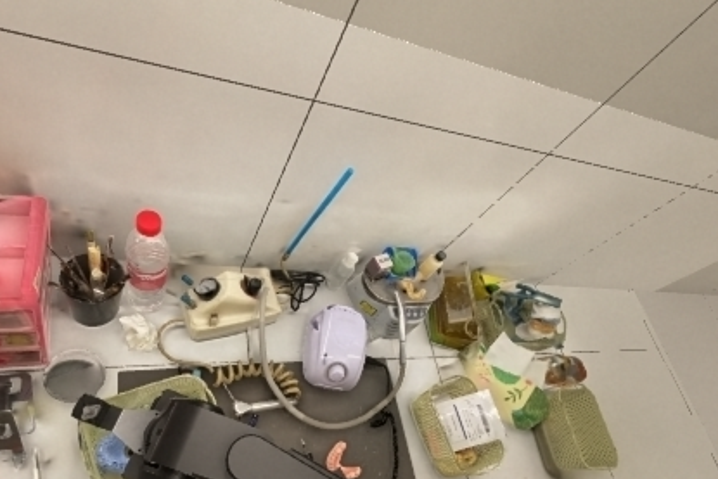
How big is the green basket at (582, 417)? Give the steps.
Actual span ≈ 17.4 cm
Edge pixels: (561, 387), (591, 470)
Span in the image = √((591 − 561)² + (470 − 387)²) = 88 px
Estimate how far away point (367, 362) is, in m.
0.845
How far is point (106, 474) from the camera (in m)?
0.617
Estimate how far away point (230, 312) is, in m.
0.757
